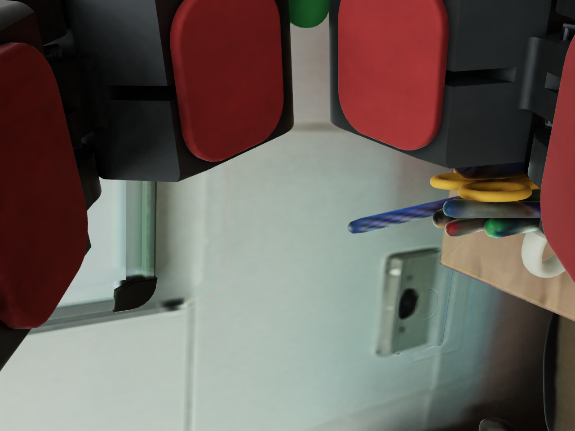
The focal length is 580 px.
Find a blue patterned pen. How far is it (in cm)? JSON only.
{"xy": [415, 214], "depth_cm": 30.0}
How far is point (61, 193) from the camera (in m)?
0.083
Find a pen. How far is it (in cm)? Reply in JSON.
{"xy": [526, 207], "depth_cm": 28.7}
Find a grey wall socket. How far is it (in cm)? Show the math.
Pixel: (430, 279)
Opposite edges: (417, 351), (429, 252)
Apparent size = sqrt((429 - 417)**2 + (351 - 252)**2) = 100 px
Actual size ~ 11.6 cm
Distance = focal length * actual size / apparent size = 580 * 11.6 / 100 = 67.3 cm
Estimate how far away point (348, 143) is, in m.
0.533
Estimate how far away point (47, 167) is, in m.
0.079
